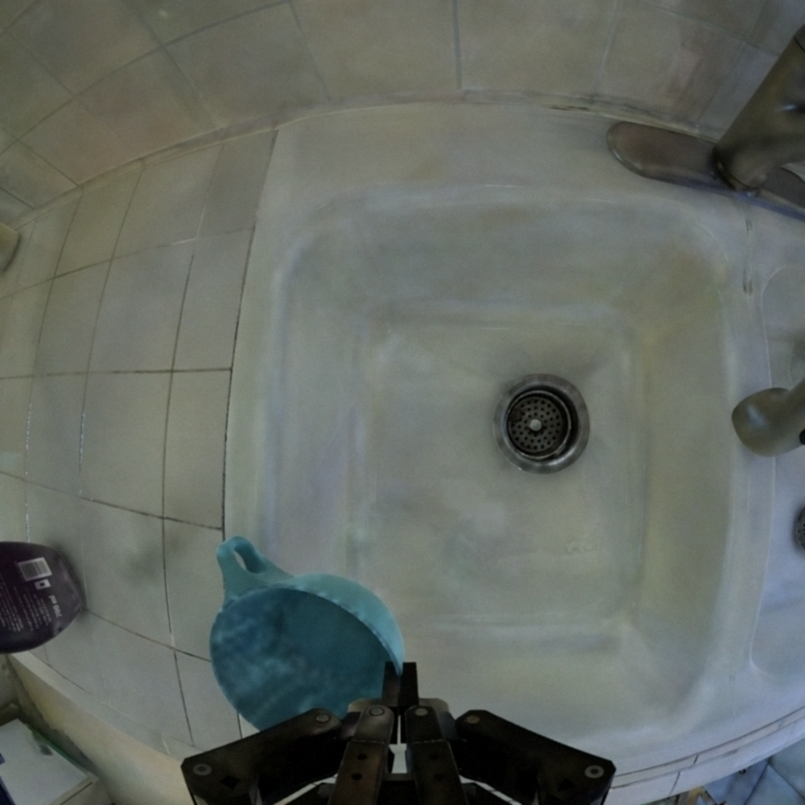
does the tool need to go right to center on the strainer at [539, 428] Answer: Yep
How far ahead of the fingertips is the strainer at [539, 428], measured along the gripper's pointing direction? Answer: Around 29.8 cm to go.
